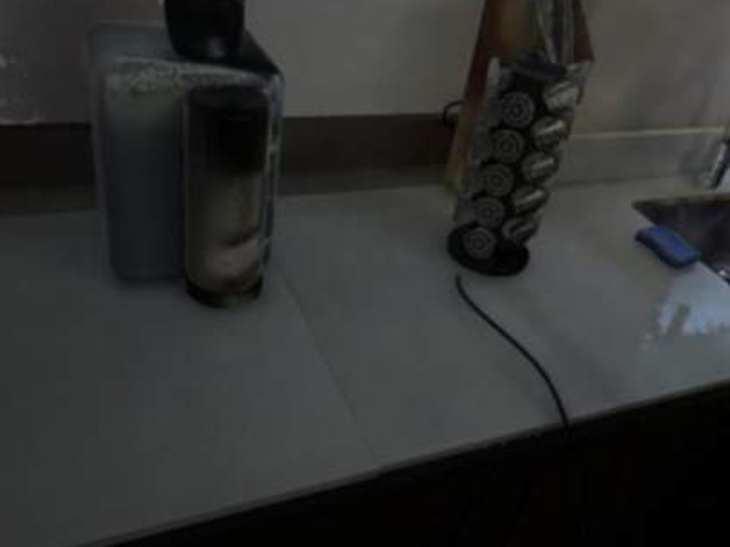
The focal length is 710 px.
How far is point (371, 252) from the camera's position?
120.3 centimetres

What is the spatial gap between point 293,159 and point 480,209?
416 mm

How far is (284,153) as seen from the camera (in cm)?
136.2

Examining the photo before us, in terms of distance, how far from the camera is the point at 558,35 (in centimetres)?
123.3

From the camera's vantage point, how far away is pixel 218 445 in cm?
83.3

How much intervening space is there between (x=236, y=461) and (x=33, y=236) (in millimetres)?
536

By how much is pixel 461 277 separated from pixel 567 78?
35.4cm

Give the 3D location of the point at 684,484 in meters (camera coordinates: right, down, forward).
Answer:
(0.584, 0.386, 1.294)

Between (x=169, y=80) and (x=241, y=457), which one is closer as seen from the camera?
(x=241, y=457)

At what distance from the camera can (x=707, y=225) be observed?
1670 millimetres

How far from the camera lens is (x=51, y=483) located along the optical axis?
763 mm

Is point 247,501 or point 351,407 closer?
point 247,501

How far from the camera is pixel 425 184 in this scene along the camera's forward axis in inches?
56.40

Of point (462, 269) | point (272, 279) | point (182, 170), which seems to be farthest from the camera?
point (462, 269)

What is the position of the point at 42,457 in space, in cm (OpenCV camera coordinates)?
(-34.9, 19.9, 78.7)

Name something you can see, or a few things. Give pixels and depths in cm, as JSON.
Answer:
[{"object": "coffee machine", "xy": [214, 224], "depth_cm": 95.1}, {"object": "coffee pod carousel", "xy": [506, 198], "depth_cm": 113.5}, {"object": "blue sponge", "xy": [684, 254], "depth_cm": 130.9}]

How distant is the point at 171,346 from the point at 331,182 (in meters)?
0.542

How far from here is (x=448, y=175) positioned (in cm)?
140.6
